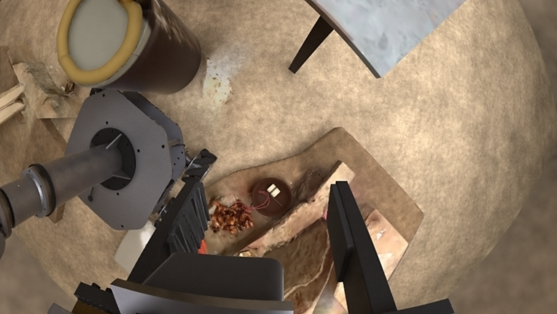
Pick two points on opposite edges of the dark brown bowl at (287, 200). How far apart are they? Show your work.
Actual size ≈ 17.7 cm
Opposite edges: (251, 197), (292, 197)
Size in pixels = 292 − 251 = 41 px
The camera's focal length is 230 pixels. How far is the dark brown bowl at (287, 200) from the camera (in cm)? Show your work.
Distance = focal length × actual size / size in pixels = 230 × 17.7 / 41 = 99.3 cm
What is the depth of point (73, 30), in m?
0.383
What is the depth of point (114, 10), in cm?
39.2
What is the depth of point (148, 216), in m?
0.800
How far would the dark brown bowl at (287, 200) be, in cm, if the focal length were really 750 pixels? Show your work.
Distance = focal length × actual size / size in pixels = 750 × 17.7 / 41 = 323.8 cm
